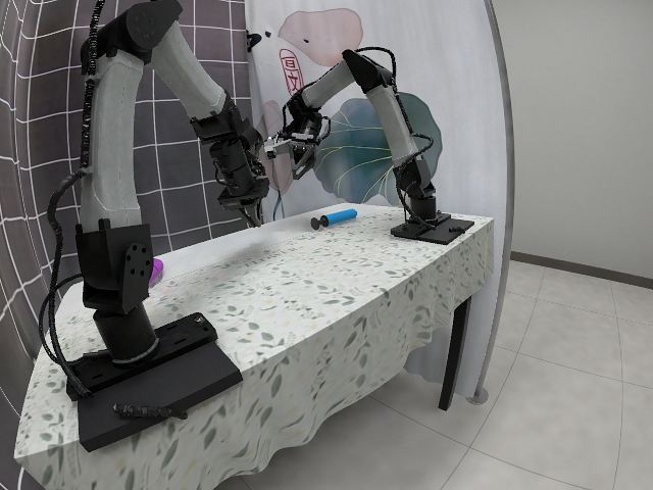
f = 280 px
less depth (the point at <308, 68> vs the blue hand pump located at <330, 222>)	blue hand pump located at <330, 222>
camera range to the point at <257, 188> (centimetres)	55
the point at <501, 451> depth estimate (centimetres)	65
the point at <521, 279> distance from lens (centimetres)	173
